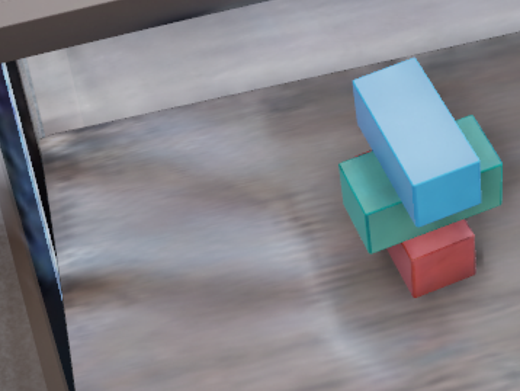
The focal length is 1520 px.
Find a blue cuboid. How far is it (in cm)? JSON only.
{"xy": [394, 98], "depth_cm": 60.8}
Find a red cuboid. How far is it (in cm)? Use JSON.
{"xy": [430, 271], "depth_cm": 63.6}
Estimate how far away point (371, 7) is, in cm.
74.3
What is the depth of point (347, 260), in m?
0.67
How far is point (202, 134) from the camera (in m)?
0.72
